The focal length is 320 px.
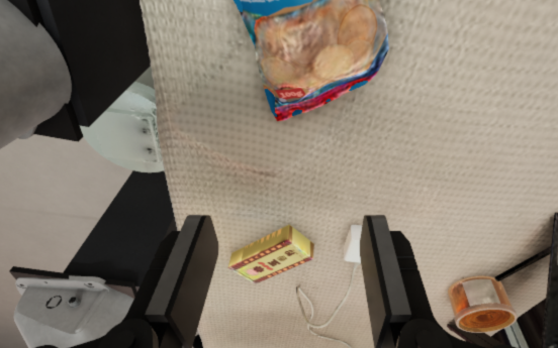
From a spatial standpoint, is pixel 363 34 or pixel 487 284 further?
pixel 487 284

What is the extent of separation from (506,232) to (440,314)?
25.6 centimetres

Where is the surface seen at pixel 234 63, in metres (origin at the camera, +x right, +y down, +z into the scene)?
(-0.039, -0.102, 0.297)

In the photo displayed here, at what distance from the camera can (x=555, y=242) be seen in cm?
36.7

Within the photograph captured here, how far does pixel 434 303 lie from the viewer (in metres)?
0.552

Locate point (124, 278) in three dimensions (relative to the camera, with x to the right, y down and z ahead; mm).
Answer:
(-282, 196, 625)

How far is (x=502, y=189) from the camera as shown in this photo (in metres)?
0.356

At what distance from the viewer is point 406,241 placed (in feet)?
0.328

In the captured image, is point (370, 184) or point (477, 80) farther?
point (370, 184)

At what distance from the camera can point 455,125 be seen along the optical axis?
308mm

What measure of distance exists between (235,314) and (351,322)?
237 millimetres

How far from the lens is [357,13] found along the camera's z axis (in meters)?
0.225

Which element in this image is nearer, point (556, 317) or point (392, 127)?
point (392, 127)

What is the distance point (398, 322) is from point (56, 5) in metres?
0.358

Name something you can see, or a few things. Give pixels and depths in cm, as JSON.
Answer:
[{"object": "black thin stick", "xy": [547, 250], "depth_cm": 41.3}, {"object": "orange round container", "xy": [475, 285], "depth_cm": 46.9}, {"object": "blue snack bag", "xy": [306, 0], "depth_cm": 21.8}]

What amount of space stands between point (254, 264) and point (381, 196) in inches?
8.39

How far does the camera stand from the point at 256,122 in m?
0.338

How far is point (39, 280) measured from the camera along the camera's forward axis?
607 mm
